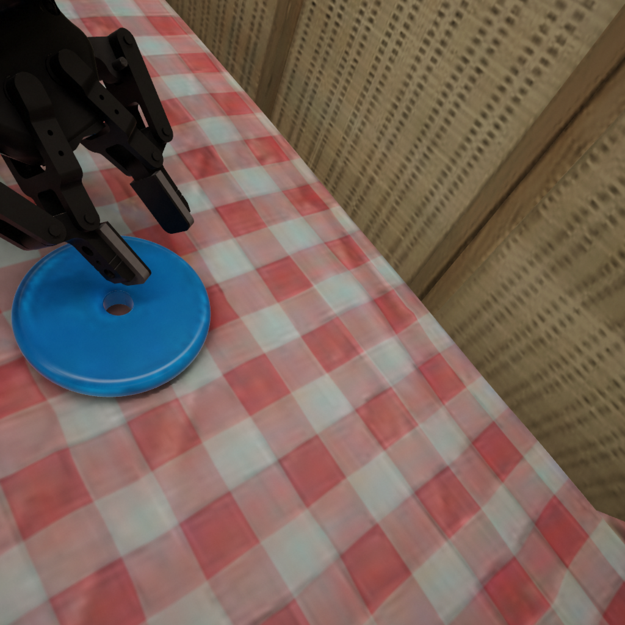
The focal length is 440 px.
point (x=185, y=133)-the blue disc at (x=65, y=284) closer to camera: blue disc at (x=65, y=284)
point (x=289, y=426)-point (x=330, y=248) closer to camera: point (x=289, y=426)
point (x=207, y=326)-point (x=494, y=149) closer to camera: point (x=207, y=326)
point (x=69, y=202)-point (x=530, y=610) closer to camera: point (x=69, y=202)
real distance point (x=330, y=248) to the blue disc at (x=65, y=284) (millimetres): 191
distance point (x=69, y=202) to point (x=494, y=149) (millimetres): 482
